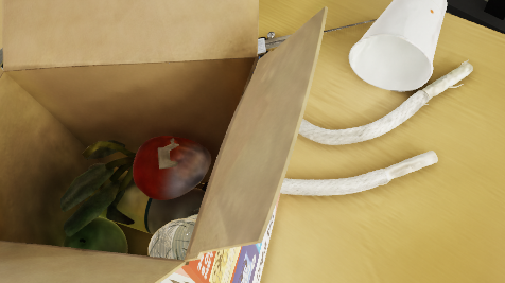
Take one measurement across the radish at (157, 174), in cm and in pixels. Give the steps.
Physical size ≈ 16.6 cm
Edge pixels: (65, 192), (211, 164)
Size in pixels = sqrt((211 - 65)^2 + (192 - 164)^2) = 149 px
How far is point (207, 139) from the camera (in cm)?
43.4
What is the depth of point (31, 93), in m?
0.42
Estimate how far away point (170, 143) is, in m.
0.42
